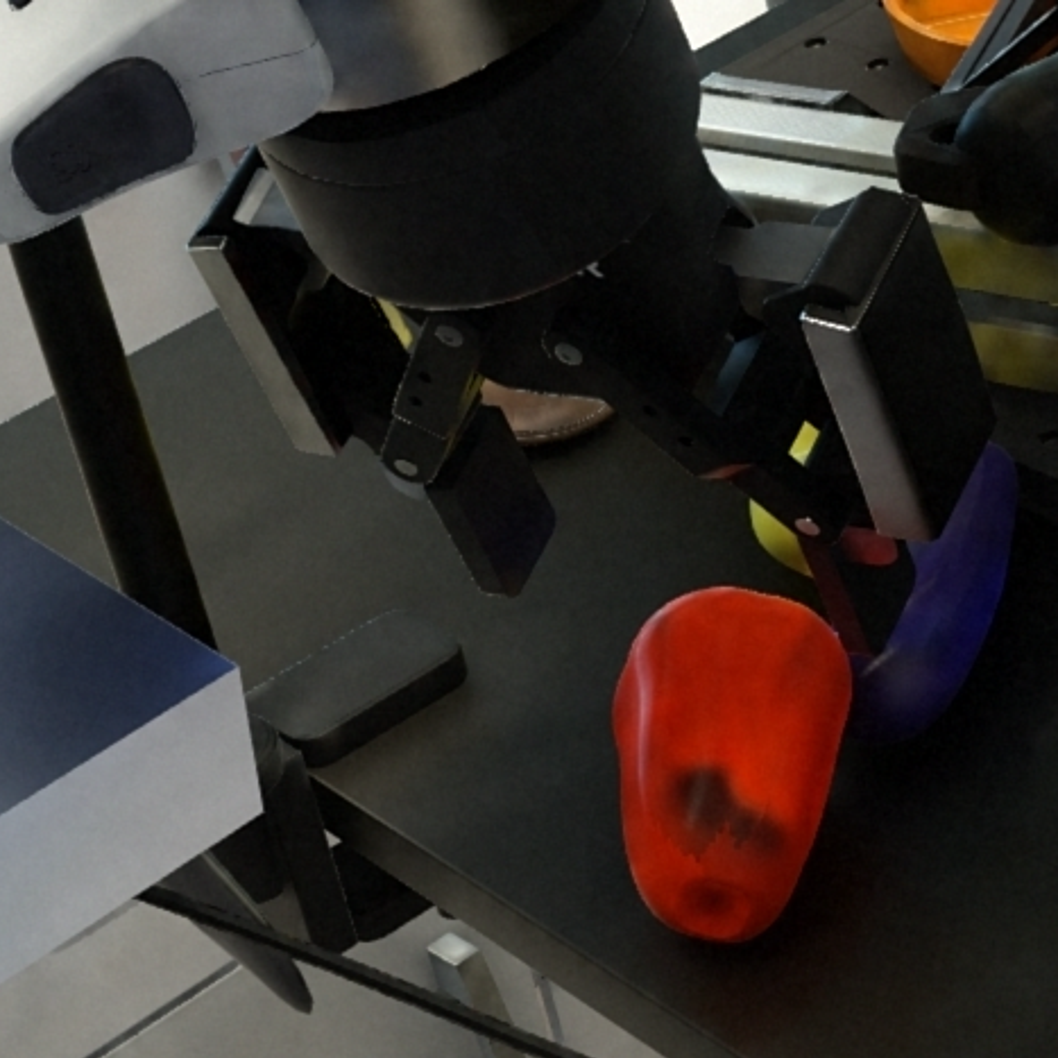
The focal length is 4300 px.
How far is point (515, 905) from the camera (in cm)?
86.8
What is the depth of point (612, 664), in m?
0.933
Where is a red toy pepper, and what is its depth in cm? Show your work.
Pixel: (705, 771)
Edges: (616, 736), (828, 790)
Span in the image = √((828 - 616)² + (790 - 736)²) = 219 px
Real span ≈ 4.4 cm
Depth = focal length · real span / span in the image = 4300 · 4.4 / 219 = 86.4 cm
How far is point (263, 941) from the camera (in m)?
0.786
